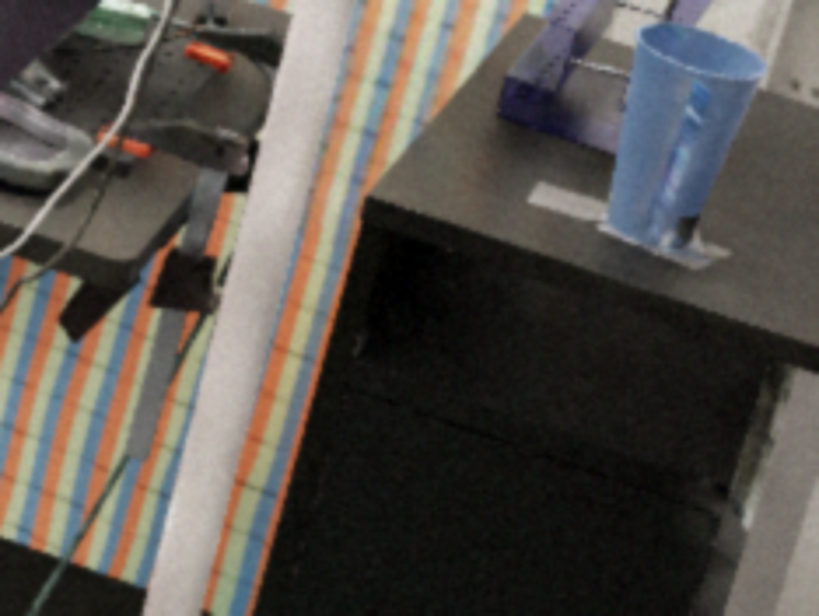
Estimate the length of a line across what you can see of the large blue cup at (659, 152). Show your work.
Physical size ≈ 15.4 cm
Edges: (623, 241), (710, 31)
Size in pixels = √((710 - 623)² + (241 - 31)²) = 227 px
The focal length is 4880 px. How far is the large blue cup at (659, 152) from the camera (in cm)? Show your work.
Depth = focal length × physical size / size in pixels = 4880 × 15.4 / 227 = 331.1 cm
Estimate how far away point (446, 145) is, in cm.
337.9
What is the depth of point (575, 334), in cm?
341.9
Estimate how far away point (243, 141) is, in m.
3.427
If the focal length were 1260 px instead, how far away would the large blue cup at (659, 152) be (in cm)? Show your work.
Depth = focal length × physical size / size in pixels = 1260 × 15.4 / 227 = 85.5 cm
